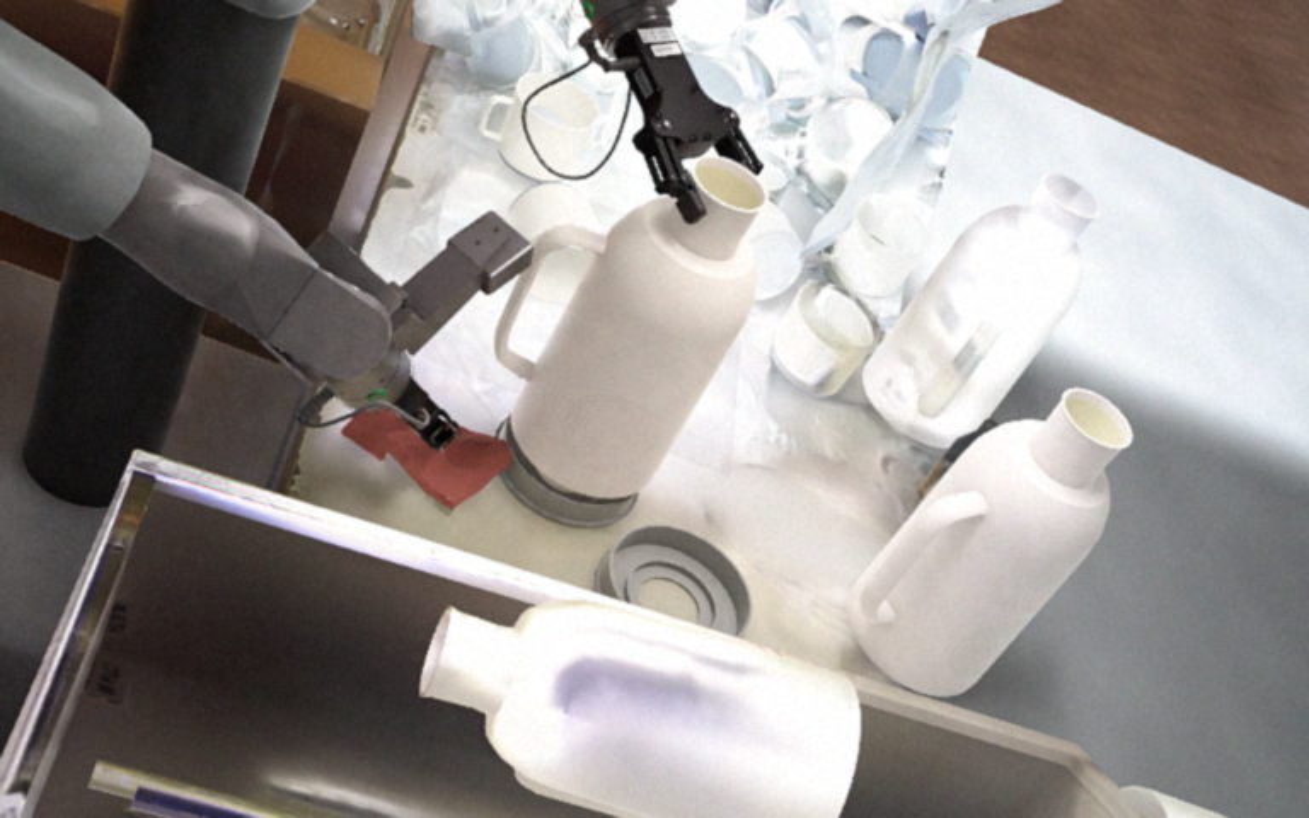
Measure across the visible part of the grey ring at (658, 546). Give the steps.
True size ≈ 12.7 cm
Edges: (607, 550), (751, 596)
Size in the image = √((751 - 607)² + (596 - 550)²) = 151 px
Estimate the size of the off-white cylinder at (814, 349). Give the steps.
True size ≈ 11.3 cm
Edges: (791, 386), (852, 294)
Size in the image = √((852 - 791)² + (386 - 294)²) = 110 px
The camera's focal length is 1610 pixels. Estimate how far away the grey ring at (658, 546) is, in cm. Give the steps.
Depth = focal length · true size / size in the image = 1610 · 12.7 / 151 = 135.4 cm
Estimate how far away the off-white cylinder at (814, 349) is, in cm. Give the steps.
Depth = focal length · true size / size in the image = 1610 · 11.3 / 110 = 165.4 cm
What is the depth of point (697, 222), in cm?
115.8
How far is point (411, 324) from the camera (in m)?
1.086
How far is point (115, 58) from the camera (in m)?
1.280
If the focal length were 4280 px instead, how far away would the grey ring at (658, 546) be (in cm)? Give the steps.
Depth = focal length · true size / size in the image = 4280 · 12.7 / 151 = 360.0 cm
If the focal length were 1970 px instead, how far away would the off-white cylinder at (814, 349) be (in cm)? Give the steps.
Depth = focal length · true size / size in the image = 1970 · 11.3 / 110 = 202.4 cm
